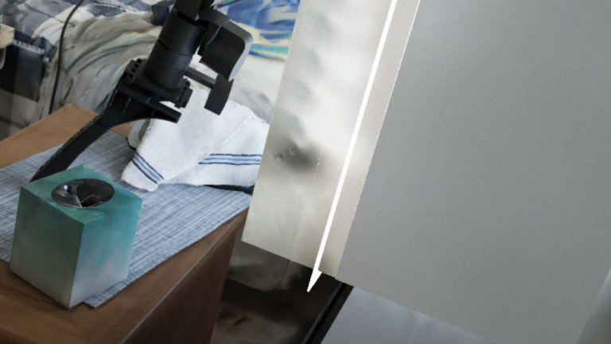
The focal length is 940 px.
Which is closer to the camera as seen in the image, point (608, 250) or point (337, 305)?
point (608, 250)

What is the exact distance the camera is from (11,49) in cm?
213.5

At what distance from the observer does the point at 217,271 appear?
1673mm

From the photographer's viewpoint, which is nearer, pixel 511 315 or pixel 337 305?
pixel 511 315

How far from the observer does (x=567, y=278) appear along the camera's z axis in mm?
1119

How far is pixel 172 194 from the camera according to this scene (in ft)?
5.058

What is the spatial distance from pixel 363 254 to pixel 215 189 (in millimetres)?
464

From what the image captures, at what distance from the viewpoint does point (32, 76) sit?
2.144 metres

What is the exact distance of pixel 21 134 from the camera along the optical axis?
1602 mm

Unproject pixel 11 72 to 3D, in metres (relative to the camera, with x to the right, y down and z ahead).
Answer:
(-0.673, -0.228, 2.157)

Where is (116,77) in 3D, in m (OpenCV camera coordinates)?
(-0.413, -0.206, 2.061)

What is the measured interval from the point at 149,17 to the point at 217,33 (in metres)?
1.095

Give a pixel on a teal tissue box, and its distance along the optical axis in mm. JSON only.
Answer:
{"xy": [62, 258], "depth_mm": 1188}

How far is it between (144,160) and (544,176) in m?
0.711

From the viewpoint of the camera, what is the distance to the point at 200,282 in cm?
158.3

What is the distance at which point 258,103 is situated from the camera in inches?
80.62

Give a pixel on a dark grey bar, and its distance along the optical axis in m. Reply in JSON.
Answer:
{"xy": [60, 162], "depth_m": 1.408}

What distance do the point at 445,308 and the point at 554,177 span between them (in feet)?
0.728

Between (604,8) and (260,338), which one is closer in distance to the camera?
(604,8)
